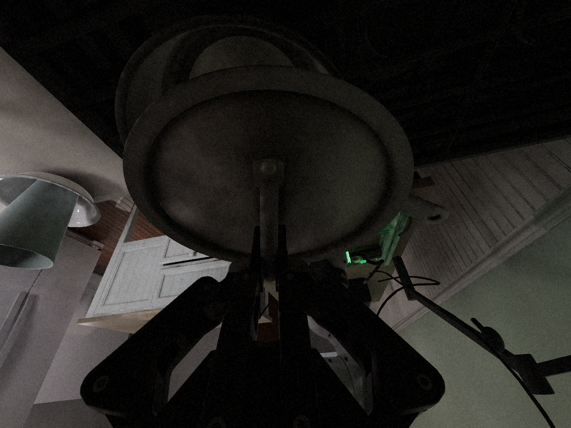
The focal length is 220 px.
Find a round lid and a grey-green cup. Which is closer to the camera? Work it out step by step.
Round lid: at (193, 146), depth ≈ 12.2 cm
Grey-green cup: at (43, 203), depth ≈ 32.9 cm
Depths: 12.2 < 32.9
Closer to the camera: round lid
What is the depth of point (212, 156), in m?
0.124
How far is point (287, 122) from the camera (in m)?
0.112
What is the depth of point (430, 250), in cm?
115.8
